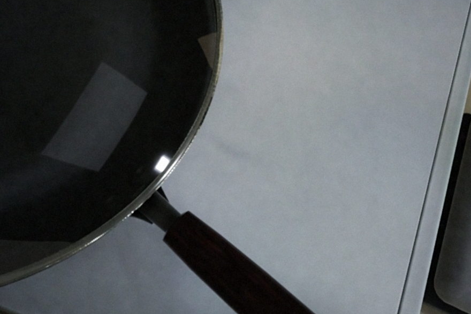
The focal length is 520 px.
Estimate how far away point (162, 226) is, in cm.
30.6
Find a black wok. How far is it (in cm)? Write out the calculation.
Location: (249, 278)
Edges: (231, 308), (264, 270)
Apparent size = √((264 - 231)² + (308 - 270)²) = 50 px
Physical size ≈ 2.8 cm
Depth = focal length · physical size / apparent size = 520 · 2.8 / 50 = 29.1 cm
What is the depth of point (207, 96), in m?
0.33
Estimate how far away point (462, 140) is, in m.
1.29
